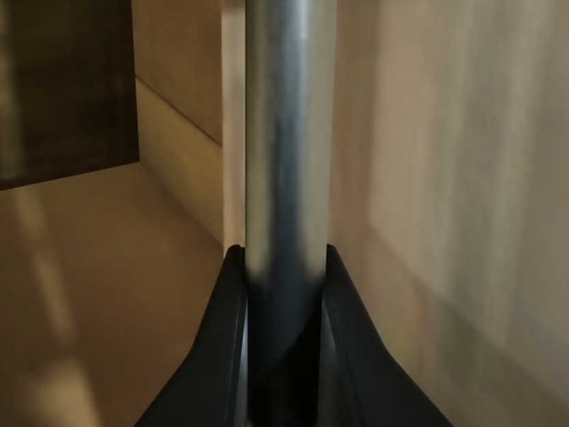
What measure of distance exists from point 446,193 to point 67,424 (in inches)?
18.48

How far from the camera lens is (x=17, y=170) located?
982 mm

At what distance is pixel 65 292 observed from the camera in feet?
2.305

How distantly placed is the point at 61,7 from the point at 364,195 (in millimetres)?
817

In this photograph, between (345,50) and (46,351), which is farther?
(46,351)

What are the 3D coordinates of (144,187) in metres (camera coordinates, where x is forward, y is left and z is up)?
(0.855, 0.123, 0.023)

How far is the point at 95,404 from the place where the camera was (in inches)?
23.38

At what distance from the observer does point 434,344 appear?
0.165m

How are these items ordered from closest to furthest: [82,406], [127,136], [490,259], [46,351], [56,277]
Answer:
[490,259] → [82,406] → [46,351] → [56,277] → [127,136]

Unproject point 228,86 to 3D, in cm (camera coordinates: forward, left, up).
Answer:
(21.4, 1.2, 2.8)

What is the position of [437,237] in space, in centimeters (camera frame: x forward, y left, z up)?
(15.7, -2.5, -0.4)

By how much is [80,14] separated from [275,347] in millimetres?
855

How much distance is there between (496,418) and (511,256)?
0.028 m

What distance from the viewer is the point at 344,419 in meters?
0.125

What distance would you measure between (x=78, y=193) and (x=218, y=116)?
188mm

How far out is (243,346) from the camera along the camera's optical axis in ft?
0.445

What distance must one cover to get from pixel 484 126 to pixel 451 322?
3.5 centimetres

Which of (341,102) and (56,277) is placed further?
(56,277)

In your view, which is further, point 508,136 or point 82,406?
point 82,406

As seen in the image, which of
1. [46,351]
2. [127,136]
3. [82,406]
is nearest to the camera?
[82,406]

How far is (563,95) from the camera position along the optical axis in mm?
126

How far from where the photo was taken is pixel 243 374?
0.447 ft

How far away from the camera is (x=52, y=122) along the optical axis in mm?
979
